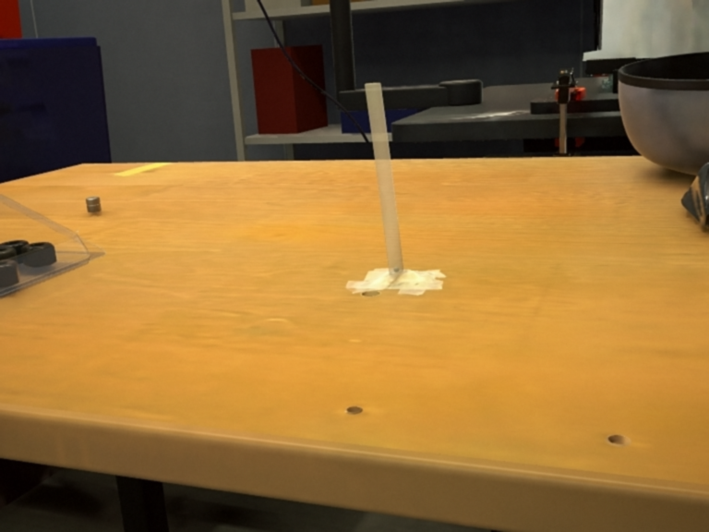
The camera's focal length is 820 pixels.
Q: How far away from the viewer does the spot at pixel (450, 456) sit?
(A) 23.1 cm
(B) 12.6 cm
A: (A)
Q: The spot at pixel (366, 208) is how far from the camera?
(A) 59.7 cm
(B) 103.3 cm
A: (A)
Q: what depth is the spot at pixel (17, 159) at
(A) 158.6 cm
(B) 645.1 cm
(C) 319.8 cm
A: (A)
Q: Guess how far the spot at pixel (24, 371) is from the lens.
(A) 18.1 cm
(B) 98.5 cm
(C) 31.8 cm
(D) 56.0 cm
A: (C)
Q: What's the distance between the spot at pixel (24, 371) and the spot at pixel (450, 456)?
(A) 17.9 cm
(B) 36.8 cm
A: (A)
